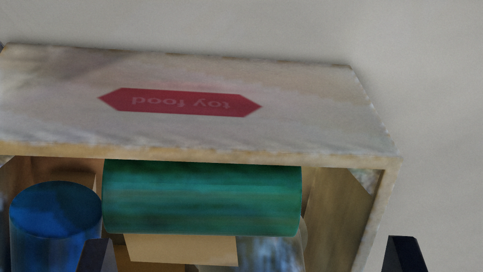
The surface at (31, 97) sits 0.167 metres from the camera.
Seen from the wrist camera, the surface at (203, 240) is offset from the fingertips by 0.015 metres to the left.
With respect to the fingers, the surface at (182, 125) is located on the left.
To center on the surface at (31, 97), the arm must translate left.
In the pointing direction, the distance still to close between the jaws and the surface at (203, 240) is 0.023 metres.
The approach depth from the fingertips to the surface at (182, 125) is about 0.034 metres.
